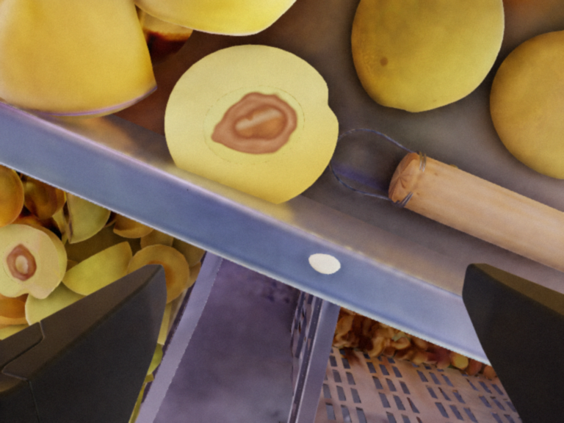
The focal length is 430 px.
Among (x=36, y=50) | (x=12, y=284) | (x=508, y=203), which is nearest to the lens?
(x=36, y=50)

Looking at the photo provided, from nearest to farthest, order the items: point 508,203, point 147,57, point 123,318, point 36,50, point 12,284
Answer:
point 123,318
point 36,50
point 147,57
point 508,203
point 12,284

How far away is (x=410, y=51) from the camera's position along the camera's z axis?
159 millimetres

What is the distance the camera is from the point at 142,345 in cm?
9.1

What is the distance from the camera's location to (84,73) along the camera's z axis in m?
0.13

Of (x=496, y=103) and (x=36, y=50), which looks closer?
(x=36, y=50)

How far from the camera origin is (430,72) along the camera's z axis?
16.1 cm

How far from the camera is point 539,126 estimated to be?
0.17 meters

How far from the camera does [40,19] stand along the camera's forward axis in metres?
0.12

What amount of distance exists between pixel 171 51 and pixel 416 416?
1.562 feet

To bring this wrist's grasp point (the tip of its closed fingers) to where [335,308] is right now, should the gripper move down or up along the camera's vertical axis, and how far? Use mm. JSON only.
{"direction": "down", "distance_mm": 55}

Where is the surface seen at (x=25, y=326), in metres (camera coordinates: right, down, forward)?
(-0.258, 0.116, 0.431)

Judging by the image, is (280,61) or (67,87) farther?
(280,61)

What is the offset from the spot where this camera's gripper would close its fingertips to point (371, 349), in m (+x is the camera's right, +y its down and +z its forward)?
(0.117, 0.174, 0.488)

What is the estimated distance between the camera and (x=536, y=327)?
0.08 m

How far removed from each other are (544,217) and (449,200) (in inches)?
1.59

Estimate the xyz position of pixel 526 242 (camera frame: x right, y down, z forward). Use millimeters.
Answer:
(100, 13, 175)

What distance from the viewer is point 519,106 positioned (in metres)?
0.17

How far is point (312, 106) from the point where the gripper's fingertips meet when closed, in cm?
8.0

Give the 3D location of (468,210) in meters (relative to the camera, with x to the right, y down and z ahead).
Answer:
(0.075, 0.000, 0.172)

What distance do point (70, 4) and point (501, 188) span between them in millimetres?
168

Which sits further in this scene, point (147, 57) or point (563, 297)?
point (147, 57)

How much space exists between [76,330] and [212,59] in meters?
0.12

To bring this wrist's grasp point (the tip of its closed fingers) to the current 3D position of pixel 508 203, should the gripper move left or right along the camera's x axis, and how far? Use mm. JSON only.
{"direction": "right", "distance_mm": 83}

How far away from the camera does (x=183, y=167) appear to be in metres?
0.15
